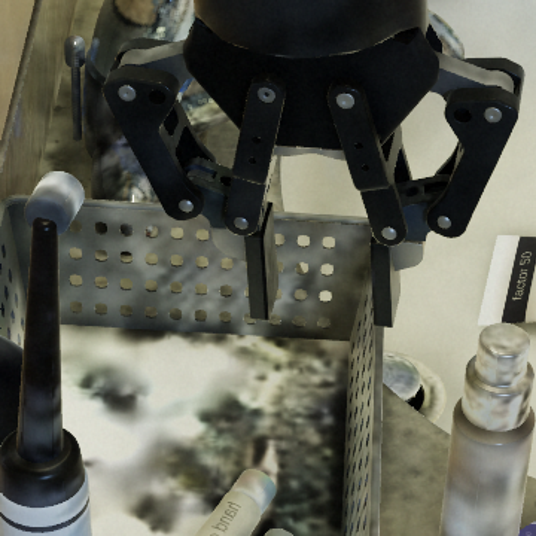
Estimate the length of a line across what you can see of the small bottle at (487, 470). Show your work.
Real span: about 2.7 cm
Endpoints: (447, 465), (526, 475)
Apparent span = sqrt((526 - 447)^2 + (475 - 465)^2) = 80 px
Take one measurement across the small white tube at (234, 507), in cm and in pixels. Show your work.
Real span: about 1.6 cm
Endpoints: (222, 498), (256, 525)
Apparent span = sqrt((256 - 222)^2 + (525 - 498)^2) = 43 px
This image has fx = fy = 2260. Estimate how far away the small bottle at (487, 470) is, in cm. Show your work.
Depth = focal length * real span / apparent span = 2260 * 2.7 / 80 = 76.3 cm
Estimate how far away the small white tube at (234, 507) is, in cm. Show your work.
Depth = focal length * real span / apparent span = 2260 * 1.6 / 43 = 84.1 cm
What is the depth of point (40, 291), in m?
0.591
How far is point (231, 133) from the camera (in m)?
1.027
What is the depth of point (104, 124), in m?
0.980
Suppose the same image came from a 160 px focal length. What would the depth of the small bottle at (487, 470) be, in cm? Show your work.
Depth = focal length * real span / apparent span = 160 * 2.7 / 80 = 5.4 cm
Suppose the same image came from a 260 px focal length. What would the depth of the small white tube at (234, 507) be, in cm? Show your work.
Depth = focal length * real span / apparent span = 260 * 1.6 / 43 = 9.7 cm
